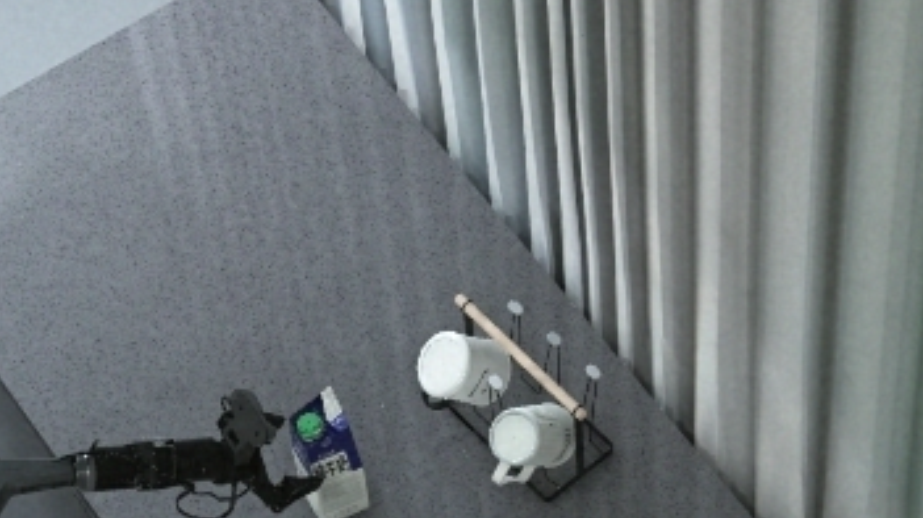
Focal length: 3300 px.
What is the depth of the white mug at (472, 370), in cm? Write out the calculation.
Real size ≈ 12.4 cm
Opposite edges: (418, 370), (510, 370)
Size in pixels = 510 - 418 = 92 px
Distance from the camera = focal length × real size / size in pixels = 3300 × 12.4 / 92 = 444.8 cm
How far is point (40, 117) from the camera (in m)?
4.912
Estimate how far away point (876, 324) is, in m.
3.726
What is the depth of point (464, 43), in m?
4.534
